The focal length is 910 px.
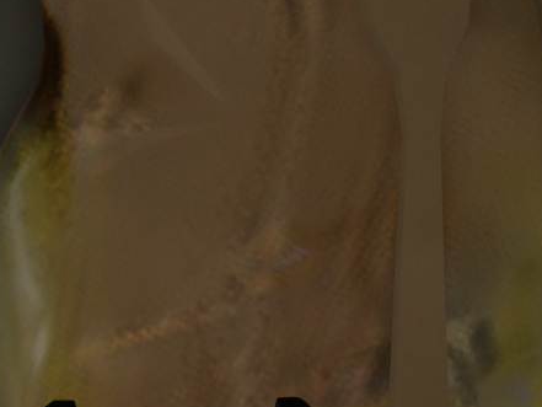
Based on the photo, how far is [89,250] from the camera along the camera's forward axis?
16.4 centimetres

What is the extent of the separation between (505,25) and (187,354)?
8.9cm

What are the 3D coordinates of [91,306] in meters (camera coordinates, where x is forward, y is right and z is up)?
(0.160, -0.032, -0.018)

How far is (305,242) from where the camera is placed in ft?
0.548

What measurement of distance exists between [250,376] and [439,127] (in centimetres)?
5.7

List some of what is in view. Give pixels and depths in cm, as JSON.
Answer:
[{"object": "brown fork", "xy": [404, 28], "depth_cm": 17.3}]

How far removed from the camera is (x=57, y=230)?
0.165m

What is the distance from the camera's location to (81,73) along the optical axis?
0.561 ft

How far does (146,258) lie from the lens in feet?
0.535

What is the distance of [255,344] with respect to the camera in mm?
164

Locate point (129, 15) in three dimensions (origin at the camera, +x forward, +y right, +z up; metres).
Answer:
(0.171, -0.027, 0.036)

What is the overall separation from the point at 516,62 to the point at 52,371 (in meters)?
0.105

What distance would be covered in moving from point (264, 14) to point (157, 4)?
0.021 meters

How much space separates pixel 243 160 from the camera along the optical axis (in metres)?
0.168

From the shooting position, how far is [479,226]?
0.566ft
